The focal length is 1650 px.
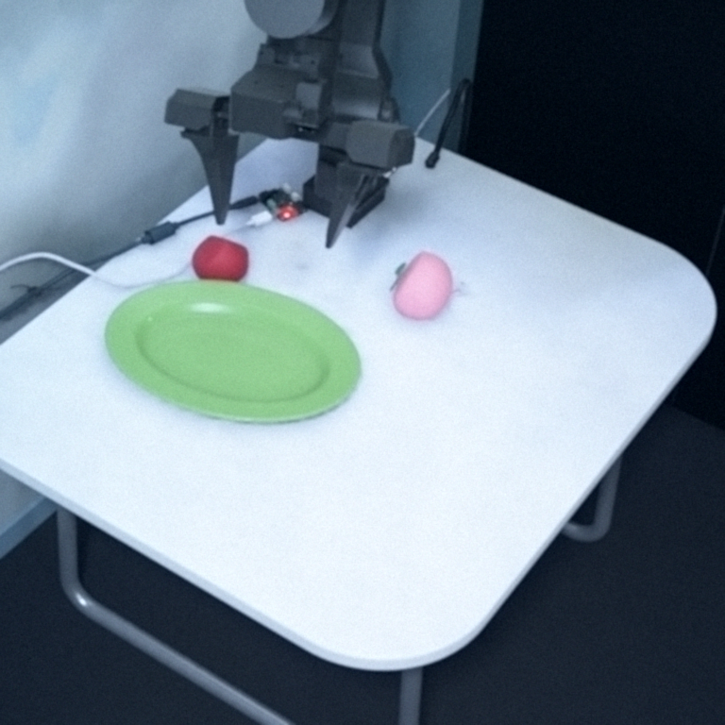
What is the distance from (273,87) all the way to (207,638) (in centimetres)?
66.1

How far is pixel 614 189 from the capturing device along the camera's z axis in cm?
176.1

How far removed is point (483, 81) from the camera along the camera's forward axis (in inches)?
70.11

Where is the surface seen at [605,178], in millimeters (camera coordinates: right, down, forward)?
(260, -196, 1760)

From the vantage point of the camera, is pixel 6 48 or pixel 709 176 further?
pixel 709 176

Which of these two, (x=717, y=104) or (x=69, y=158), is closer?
(x=69, y=158)

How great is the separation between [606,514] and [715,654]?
0.177 meters

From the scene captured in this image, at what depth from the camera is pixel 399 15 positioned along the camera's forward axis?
1.933 meters

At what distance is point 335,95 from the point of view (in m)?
1.495

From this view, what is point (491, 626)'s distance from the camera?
5.489ft

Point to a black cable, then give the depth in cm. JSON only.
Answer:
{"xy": [162, 232], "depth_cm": 155.8}

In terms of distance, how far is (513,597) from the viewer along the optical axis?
5.586ft

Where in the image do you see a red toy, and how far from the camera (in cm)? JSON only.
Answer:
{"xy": [210, 261], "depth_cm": 149.3}

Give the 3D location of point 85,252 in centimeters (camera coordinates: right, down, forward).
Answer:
(-26.8, -10.6, 159.3)

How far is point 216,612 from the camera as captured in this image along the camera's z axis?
1.664 metres

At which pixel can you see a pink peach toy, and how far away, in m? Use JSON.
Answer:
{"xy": [416, 282], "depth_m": 1.470}

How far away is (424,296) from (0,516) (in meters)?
0.516

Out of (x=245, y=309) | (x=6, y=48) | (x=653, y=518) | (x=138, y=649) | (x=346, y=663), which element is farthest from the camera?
(x=653, y=518)

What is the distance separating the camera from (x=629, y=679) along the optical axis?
5.367ft

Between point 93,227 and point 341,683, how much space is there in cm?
50.4

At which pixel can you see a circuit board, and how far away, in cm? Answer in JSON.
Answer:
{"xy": [290, 208], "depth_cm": 160.5}

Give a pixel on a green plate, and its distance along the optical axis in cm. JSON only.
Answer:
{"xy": [219, 376], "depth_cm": 142.9}
